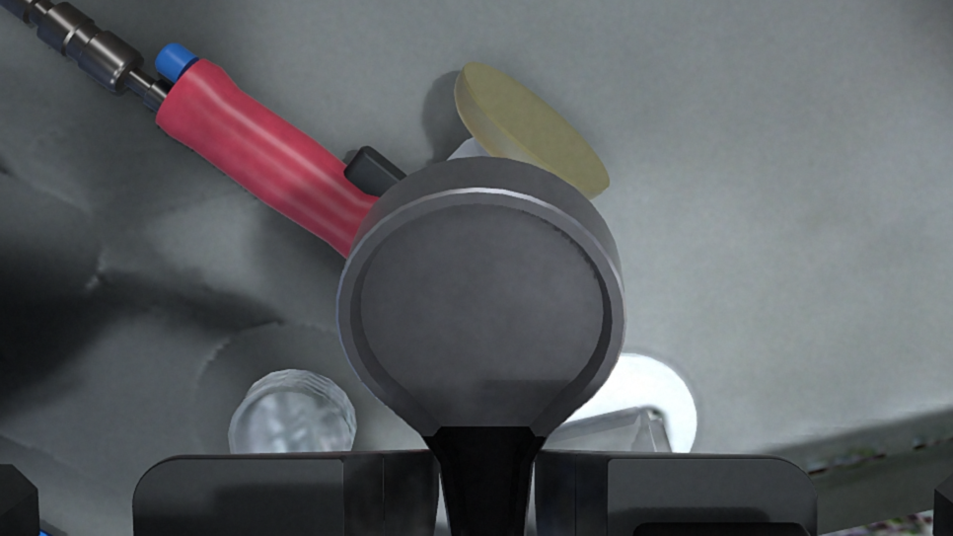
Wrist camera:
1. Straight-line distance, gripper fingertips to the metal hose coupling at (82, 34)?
24.8 centimeters
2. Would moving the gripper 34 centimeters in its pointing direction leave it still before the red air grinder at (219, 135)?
nope
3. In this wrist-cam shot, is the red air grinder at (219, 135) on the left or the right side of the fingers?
left
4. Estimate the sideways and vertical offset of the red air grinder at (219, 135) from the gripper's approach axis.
10.9 centimeters to the left, 7.6 centimeters up
